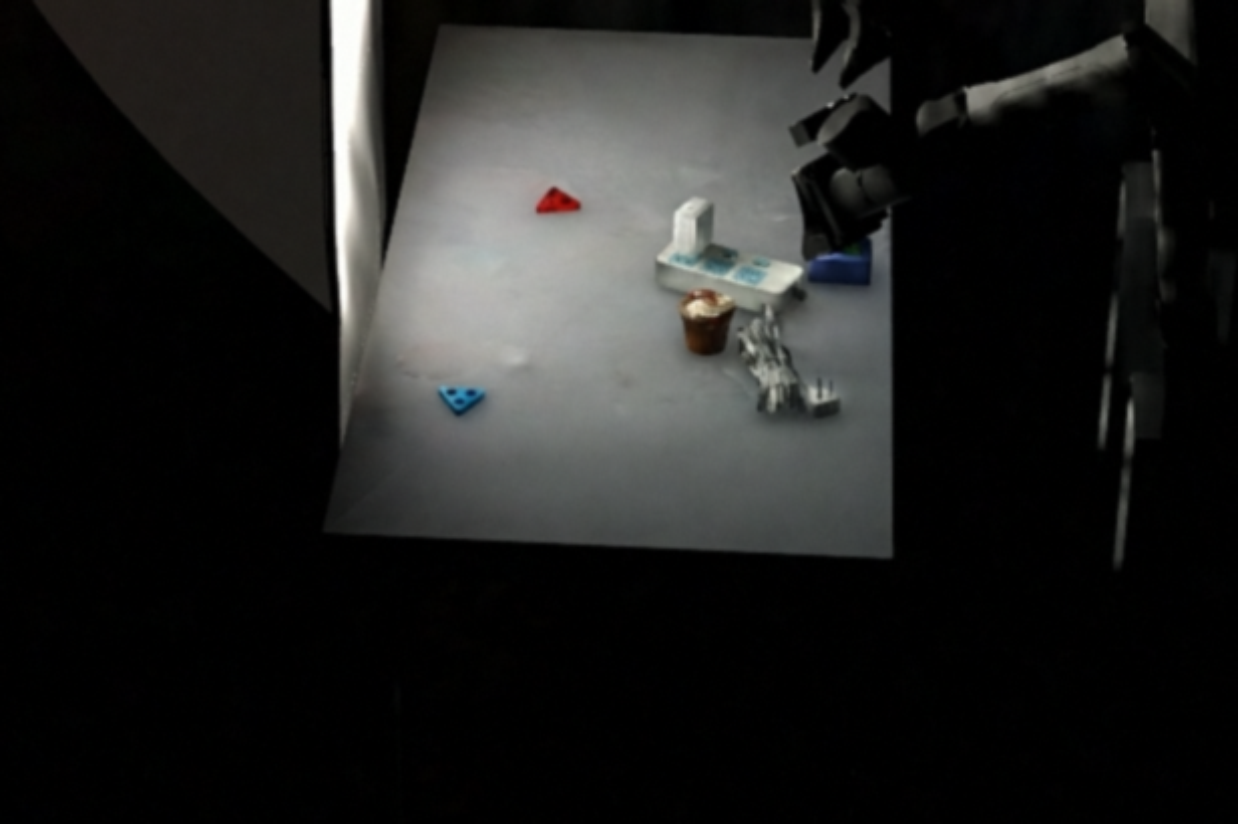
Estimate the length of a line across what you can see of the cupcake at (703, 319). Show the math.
Physical size ≈ 7.6 cm
Endpoints: (695, 353), (711, 289)
Size in the image = √((711 − 695)² + (353 − 289)²) = 66 px
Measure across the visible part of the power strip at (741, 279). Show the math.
Physical size ≈ 18.7 cm
Endpoints: (657, 256), (807, 297)
Size in the image = √((807 − 657)² + (297 − 256)²) = 156 px
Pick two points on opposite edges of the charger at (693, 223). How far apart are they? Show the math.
Physical size ≈ 7.2 cm
Endpoints: (693, 196), (693, 256)
Size in the image = 256 − 196 = 60 px
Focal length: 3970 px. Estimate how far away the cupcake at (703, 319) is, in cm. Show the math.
Distance = focal length × physical size ÷ size in the image = 3970 × 7.6 ÷ 66 = 457.2 cm
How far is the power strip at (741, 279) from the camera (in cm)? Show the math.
Distance = focal length × physical size ÷ size in the image = 3970 × 18.7 ÷ 156 = 475.9 cm
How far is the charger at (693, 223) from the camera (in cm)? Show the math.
Distance = focal length × physical size ÷ size in the image = 3970 × 7.2 ÷ 60 = 476.4 cm
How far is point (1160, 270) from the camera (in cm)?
436.3
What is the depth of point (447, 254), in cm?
471.5
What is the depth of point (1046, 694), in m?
4.886
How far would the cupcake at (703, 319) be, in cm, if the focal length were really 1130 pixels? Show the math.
Distance = focal length × physical size ÷ size in the image = 1130 × 7.6 ÷ 66 = 130.1 cm
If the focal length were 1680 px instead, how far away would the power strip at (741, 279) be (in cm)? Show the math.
Distance = focal length × physical size ÷ size in the image = 1680 × 18.7 ÷ 156 = 201.4 cm
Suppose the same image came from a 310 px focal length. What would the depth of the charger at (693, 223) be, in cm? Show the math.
Distance = focal length × physical size ÷ size in the image = 310 × 7.2 ÷ 60 = 37.2 cm
